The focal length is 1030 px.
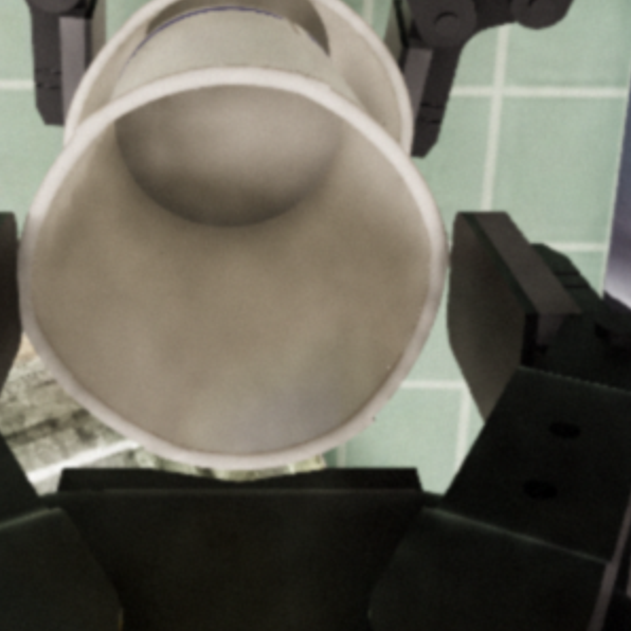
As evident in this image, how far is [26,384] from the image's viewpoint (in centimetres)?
32.3

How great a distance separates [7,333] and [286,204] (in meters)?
0.101

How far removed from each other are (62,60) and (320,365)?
8.8 cm

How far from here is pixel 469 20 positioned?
0.206 meters

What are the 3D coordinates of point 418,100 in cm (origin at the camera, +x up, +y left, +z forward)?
(4.7, -2.2, 22.1)

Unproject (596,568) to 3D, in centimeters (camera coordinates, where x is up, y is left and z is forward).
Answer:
(-1.5, -1.7, 6.8)

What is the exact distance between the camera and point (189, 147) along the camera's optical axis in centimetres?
22.7

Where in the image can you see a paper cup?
[346, 259]

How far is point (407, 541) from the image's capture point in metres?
0.069

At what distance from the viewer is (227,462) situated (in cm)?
16.7

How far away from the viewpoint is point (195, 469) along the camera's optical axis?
1.115 feet

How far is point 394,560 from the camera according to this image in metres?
0.068

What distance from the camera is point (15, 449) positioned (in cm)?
33.2

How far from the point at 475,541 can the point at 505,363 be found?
0.203ft
